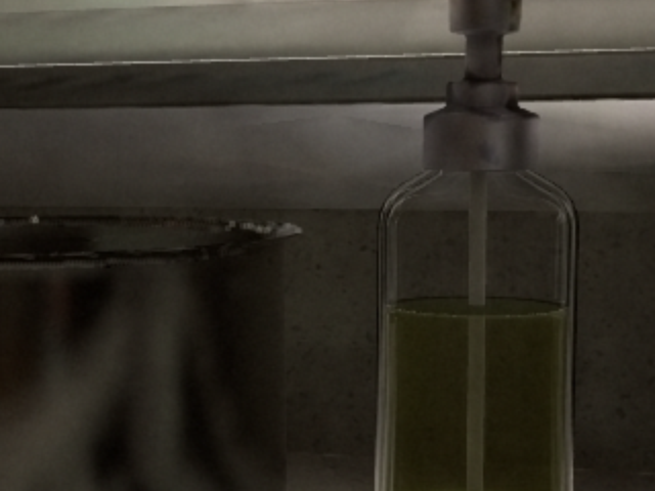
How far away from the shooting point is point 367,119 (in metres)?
0.62

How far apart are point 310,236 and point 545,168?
10.5cm

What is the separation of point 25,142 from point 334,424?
0.19 meters

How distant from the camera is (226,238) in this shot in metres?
0.48

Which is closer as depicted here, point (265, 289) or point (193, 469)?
point (193, 469)

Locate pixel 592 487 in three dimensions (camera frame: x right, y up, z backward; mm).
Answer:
(105, -96, -579)

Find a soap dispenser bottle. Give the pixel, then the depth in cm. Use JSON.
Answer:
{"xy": [486, 414], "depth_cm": 46.6}

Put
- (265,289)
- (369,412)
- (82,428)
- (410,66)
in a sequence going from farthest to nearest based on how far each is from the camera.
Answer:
1. (369,412)
2. (410,66)
3. (265,289)
4. (82,428)

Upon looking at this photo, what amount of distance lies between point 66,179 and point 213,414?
30.5cm

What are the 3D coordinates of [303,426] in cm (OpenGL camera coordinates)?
(-1.0, -8.0, -63.8)

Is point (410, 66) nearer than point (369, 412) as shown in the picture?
Yes

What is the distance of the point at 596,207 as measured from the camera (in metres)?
0.60

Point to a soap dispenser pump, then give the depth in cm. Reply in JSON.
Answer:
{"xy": [467, 125], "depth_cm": 47.5}

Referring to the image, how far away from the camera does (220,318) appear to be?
0.38 m

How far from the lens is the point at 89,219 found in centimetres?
50.4

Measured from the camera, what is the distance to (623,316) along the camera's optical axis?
60.2cm

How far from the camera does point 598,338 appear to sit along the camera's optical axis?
0.60 m

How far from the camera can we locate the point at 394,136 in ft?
2.04

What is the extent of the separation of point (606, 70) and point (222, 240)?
179 mm
